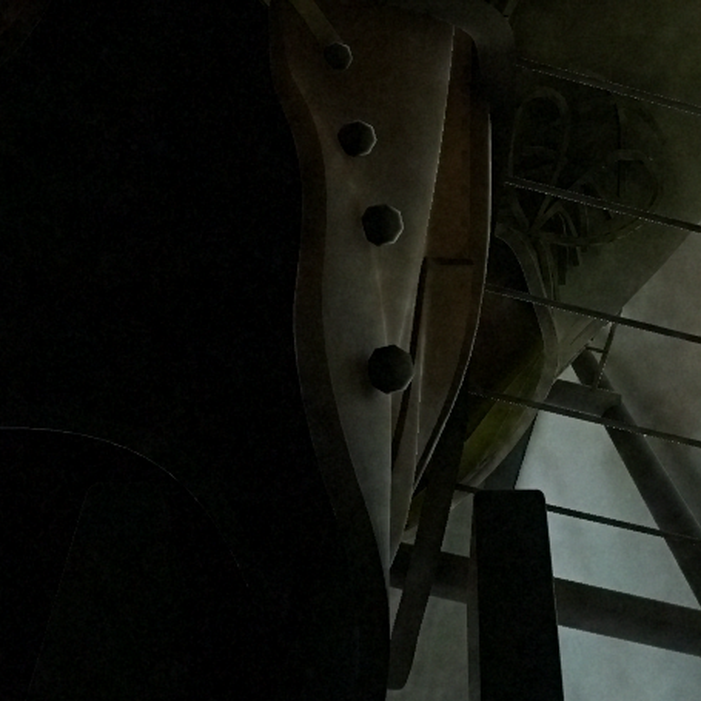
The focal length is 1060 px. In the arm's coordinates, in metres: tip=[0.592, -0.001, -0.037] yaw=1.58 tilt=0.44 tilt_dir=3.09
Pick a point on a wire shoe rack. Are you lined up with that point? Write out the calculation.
Wire shoe rack: at (686, 632)
Where the gripper would land: (344, 410)
Offset right in the image ≈ 0.088 m
Offset up in the image ≈ -0.104 m
Image right, in the arm's axes = (cos(yaw), sin(yaw)) = (cos(1.58), sin(1.58)) = (-0.009, 1.000)
Image up, in the arm's axes = (-sin(yaw), cos(yaw)) = (-1.000, -0.009)
Move = offset right × image right + offset up × image up = 0.088 × (-0.009, 1.000) + (-0.104) × (-1.000, -0.009) = (0.103, 0.089) m
New position = tip + move = (0.592, -0.001) + (0.103, 0.089) = (0.695, 0.088) m
Length of the move = √(0.103² + 0.089²) = 0.136 m
Lined up (within 0.02 m)? 0.136 ≥ 0.02, so no
